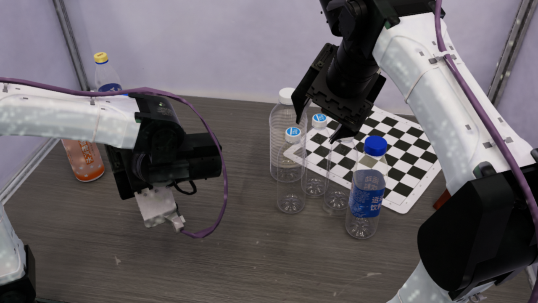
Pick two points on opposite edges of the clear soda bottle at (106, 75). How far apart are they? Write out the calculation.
Actual span ≈ 5.3 cm
Edge pixels: (95, 78), (117, 74)
Span in pixels = sqrt((117 - 95)^2 + (78 - 74)^2) = 22 px
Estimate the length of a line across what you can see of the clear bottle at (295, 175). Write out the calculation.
Actual span ≈ 6.1 cm
Edge pixels: (277, 175), (306, 175)
Span in pixels = 306 - 277 = 29 px
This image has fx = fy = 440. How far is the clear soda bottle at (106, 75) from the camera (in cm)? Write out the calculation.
Distance from the camera = focal length * actual span / span in pixels = 440 * 5.3 / 22 = 106.0 cm
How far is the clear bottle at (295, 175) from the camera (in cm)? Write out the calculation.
Distance from the camera = focal length * actual span / span in pixels = 440 * 6.1 / 29 = 92.6 cm
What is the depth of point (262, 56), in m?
1.24
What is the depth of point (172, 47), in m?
1.27
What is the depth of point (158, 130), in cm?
58.5
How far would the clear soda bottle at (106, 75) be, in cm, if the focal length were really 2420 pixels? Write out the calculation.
Distance from the camera = focal length * actual span / span in pixels = 2420 * 5.3 / 22 = 583.0 cm
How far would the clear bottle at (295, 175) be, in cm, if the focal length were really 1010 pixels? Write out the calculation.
Distance from the camera = focal length * actual span / span in pixels = 1010 * 6.1 / 29 = 212.4 cm
